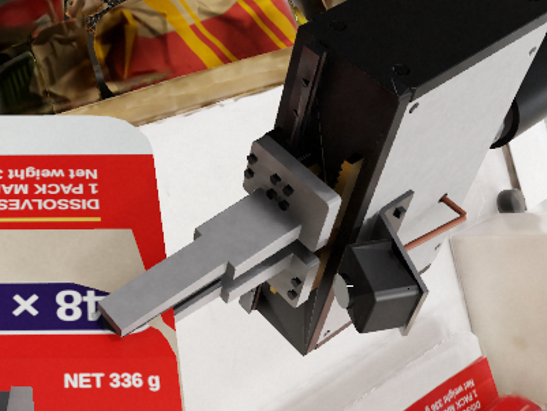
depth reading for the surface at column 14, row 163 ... 34.6 cm
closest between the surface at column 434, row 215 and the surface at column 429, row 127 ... the surface at column 429, row 127
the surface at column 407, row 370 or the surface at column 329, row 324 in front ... the surface at column 329, row 324
